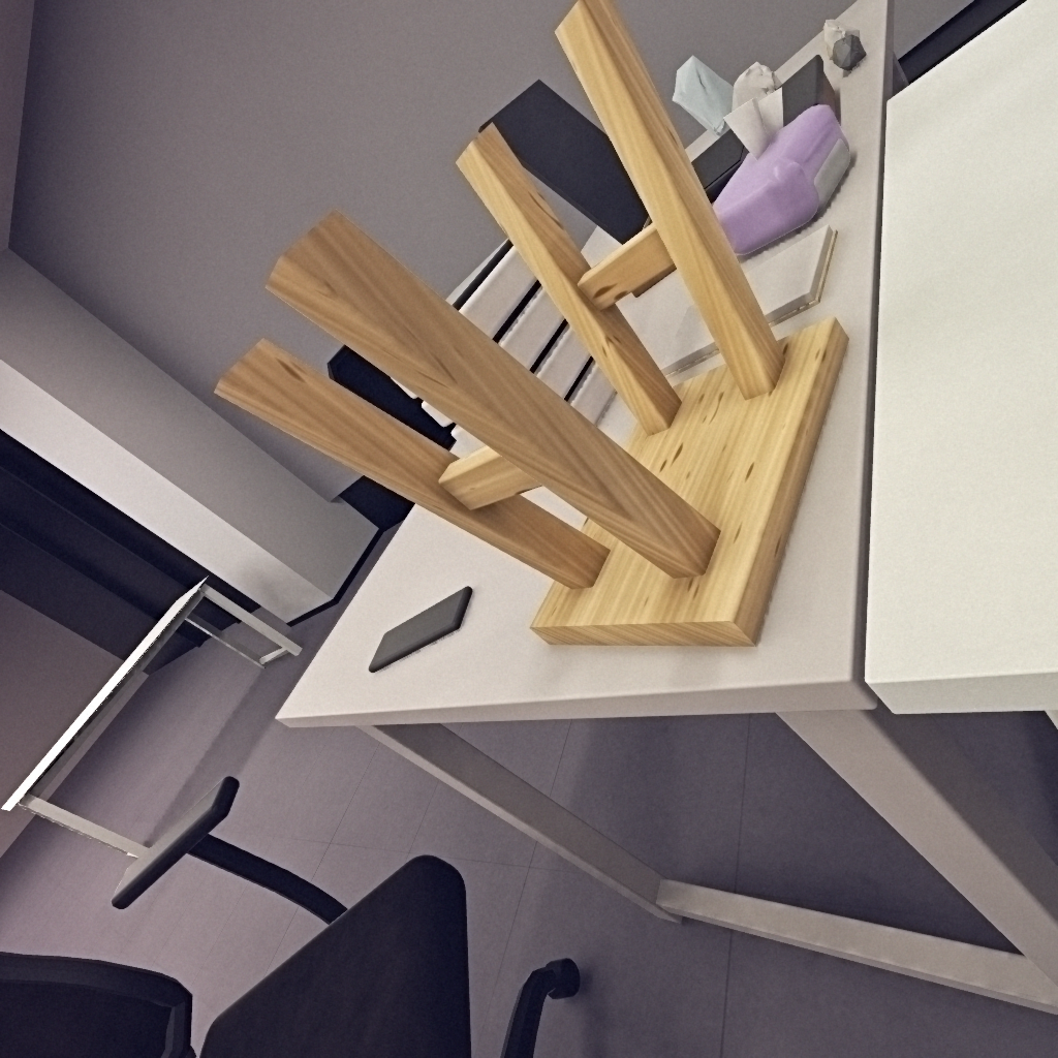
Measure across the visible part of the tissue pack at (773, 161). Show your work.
Actual size ≈ 13.2 cm
Edges: (744, 103), (804, 224)
Size in the image = √((804 − 744)² + (224 − 103)²) = 135 px
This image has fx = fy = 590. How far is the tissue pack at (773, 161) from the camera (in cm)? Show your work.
Depth = focal length × actual size ÷ size in the image = 590 × 13.2 ÷ 135 = 57.7 cm
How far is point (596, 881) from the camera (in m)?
1.157
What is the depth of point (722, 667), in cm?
28.7
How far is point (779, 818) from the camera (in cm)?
98.7
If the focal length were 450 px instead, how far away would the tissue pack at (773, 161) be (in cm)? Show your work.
Depth = focal length × actual size ÷ size in the image = 450 × 13.2 ÷ 135 = 44.0 cm
